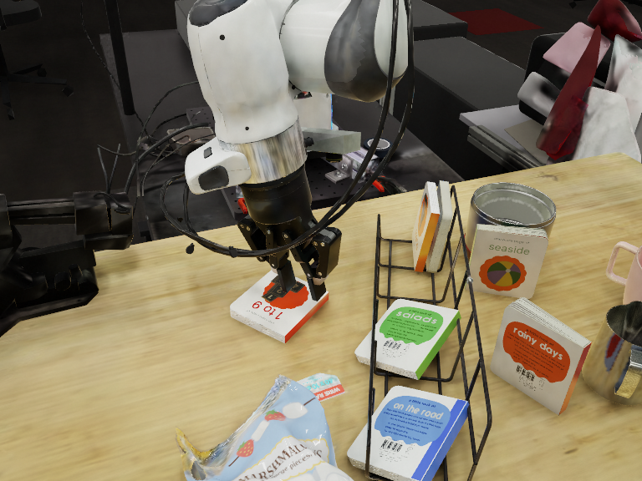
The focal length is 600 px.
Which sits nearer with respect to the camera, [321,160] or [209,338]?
[209,338]

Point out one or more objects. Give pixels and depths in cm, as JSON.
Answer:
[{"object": "black rack", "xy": [377, 270], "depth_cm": 76.0}, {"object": "white book", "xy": [521, 358], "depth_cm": 65.0}]

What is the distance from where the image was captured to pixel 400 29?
571 millimetres

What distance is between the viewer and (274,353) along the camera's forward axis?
71.0 centimetres

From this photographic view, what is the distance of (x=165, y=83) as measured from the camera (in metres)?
1.520

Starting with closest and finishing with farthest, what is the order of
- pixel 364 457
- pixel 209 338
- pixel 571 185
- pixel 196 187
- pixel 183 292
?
pixel 364 457 < pixel 196 187 < pixel 209 338 < pixel 183 292 < pixel 571 185

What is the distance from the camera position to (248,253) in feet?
2.085

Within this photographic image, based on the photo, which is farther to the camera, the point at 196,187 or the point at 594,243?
the point at 594,243

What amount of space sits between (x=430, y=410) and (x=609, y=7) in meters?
1.196

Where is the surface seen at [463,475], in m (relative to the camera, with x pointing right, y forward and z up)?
(0.138, 0.583, -0.228)

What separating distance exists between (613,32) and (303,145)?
1090 mm

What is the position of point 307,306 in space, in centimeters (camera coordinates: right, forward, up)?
(-1.7, 75.9, -8.4)

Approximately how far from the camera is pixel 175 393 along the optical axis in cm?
65.9

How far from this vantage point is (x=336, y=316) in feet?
2.513

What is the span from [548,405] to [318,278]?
28.9 centimetres

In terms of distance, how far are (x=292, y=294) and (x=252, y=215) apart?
6.08 inches

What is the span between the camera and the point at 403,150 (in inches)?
49.88

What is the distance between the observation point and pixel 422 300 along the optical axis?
2.578 feet
